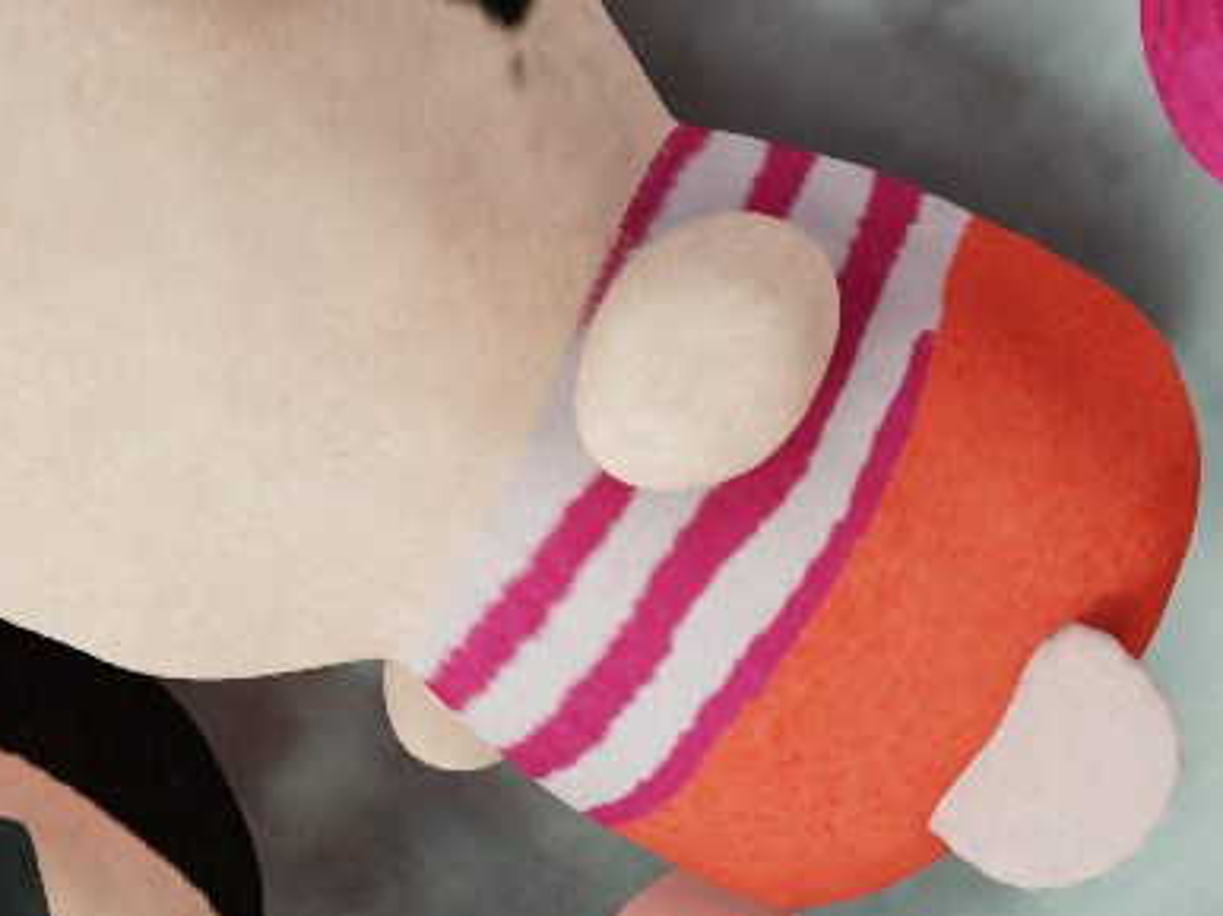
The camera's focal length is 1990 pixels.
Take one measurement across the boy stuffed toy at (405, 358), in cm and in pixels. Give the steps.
Physical size ≈ 8.2 cm
Edges: (229, 678), (601, 4)
Size in the image = √((601 - 229)² + (678 - 4)²) = 770 px
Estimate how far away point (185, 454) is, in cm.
19.0
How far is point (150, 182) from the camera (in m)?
0.175
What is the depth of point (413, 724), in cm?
26.3
